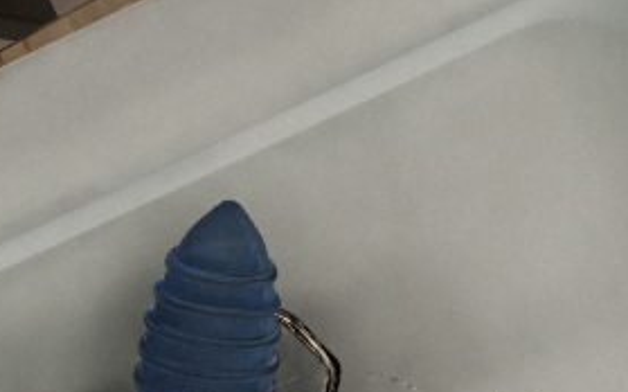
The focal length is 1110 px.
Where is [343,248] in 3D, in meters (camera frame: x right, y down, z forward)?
(0.006, 0.011, 0.236)

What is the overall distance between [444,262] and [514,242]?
0.051ft

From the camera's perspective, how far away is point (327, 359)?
0.21 metres

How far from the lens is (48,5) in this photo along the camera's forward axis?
983 millimetres

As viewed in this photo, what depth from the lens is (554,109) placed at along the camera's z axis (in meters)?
0.23

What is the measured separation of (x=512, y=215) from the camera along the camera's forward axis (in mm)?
235

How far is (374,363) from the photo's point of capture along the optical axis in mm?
239

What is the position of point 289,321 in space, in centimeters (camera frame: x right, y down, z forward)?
(-0.5, 2.3, 20.9)

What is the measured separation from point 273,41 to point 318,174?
0.07m

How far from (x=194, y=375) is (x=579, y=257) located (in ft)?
0.30

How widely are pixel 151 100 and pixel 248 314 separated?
3.9cm

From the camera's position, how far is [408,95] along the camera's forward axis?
0.23 meters

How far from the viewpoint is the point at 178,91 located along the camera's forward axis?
0.17 meters

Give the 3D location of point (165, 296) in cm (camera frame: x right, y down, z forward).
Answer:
(-2.5, 1.7, 18.7)

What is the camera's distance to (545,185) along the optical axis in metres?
0.23

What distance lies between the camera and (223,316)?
18.5cm
